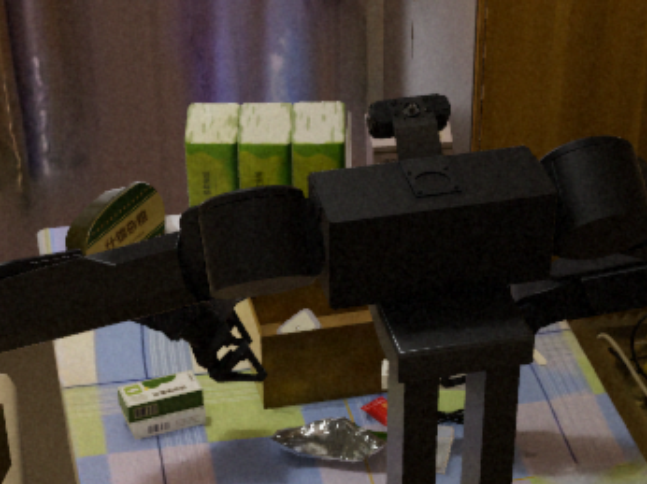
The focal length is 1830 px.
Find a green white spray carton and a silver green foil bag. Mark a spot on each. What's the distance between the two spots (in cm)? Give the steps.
Green white spray carton: at (133, 402), depth ≈ 266.1 cm
Silver green foil bag: at (328, 438), depth ≈ 262.2 cm
Offset across the image ≈ 28.7 cm
Depth offset = 266.1 - 262.2 = 3.9 cm
Straight-line distance = sqrt(offset across the image^2 + depth offset^2) = sqrt(28.7^2 + 3.9^2) = 29.0 cm
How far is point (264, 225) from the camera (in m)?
1.996
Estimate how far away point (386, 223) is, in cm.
200.1
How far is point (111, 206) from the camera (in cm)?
295.9
